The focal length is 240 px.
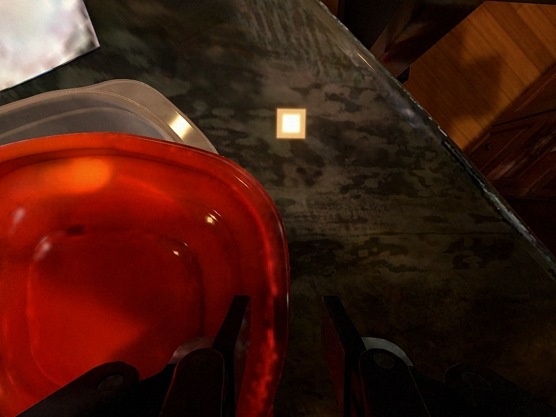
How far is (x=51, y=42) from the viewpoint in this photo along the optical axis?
0.609 feet

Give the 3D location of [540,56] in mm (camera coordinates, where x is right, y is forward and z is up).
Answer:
(1146, 1062, 663)

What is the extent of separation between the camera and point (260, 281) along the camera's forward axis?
4.49 inches

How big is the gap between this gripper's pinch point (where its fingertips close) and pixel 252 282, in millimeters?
21

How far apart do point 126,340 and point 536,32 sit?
67.88 inches

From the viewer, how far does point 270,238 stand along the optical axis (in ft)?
0.33

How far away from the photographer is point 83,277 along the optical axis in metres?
0.11

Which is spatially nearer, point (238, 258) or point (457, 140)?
point (238, 258)

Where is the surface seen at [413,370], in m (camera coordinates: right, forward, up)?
(0.036, 0.065, -0.044)

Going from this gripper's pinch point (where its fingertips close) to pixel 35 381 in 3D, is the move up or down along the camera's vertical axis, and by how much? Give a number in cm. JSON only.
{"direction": "down", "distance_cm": 3.5}

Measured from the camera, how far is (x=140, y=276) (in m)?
0.11

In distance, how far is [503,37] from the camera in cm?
105.3

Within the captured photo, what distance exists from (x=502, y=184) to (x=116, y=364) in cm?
89.6

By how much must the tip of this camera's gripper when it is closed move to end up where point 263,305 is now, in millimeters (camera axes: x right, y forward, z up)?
(-10, 9, 1)

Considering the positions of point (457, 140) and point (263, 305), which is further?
point (457, 140)

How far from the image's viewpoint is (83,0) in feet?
0.60

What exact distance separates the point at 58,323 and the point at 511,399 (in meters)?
0.16

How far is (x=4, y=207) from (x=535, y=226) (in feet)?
2.57

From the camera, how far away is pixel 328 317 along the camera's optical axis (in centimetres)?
9.0

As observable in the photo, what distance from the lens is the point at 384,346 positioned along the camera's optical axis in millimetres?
75

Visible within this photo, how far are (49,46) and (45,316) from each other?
0.661ft

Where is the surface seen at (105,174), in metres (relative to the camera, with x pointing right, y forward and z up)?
(-0.077, 0.109, 0.015)

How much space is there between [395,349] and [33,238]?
15.1 cm

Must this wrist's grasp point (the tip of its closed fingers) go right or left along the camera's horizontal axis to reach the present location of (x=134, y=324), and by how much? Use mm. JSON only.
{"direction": "left", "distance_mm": 68}
